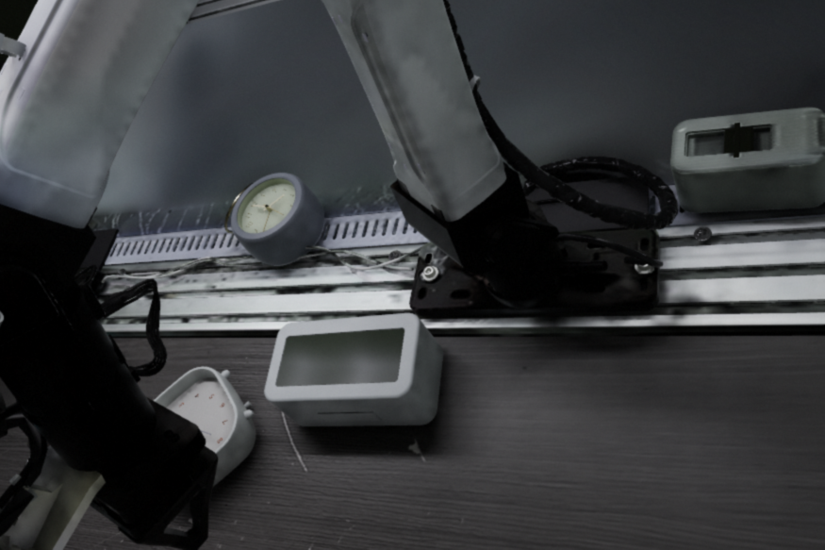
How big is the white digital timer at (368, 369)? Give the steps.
Actual size ≈ 14.3 cm
Endpoints: (268, 371), (442, 368)
Size in pixels = √((442 − 268)² + (371 − 368)²) = 174 px
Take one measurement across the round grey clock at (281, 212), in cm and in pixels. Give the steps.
Actual size ≈ 8.6 cm
Endpoints: (247, 250), (307, 186)
Size in pixels = √((307 − 247)² + (250 − 186)²) = 88 px
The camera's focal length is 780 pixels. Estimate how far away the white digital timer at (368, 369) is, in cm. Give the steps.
Distance from the camera = focal length × actual size / size in pixels = 780 × 14.3 / 174 = 64.1 cm
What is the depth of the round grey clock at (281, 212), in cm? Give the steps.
Distance from the camera = focal length × actual size / size in pixels = 780 × 8.6 / 88 = 76.2 cm
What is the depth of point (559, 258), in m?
0.612
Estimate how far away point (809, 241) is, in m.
0.562
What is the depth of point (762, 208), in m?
0.586
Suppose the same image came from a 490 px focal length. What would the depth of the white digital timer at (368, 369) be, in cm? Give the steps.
Distance from the camera = focal length × actual size / size in pixels = 490 × 14.3 / 174 = 40.3 cm
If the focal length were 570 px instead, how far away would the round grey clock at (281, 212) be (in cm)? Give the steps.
Distance from the camera = focal length × actual size / size in pixels = 570 × 8.6 / 88 = 55.7 cm
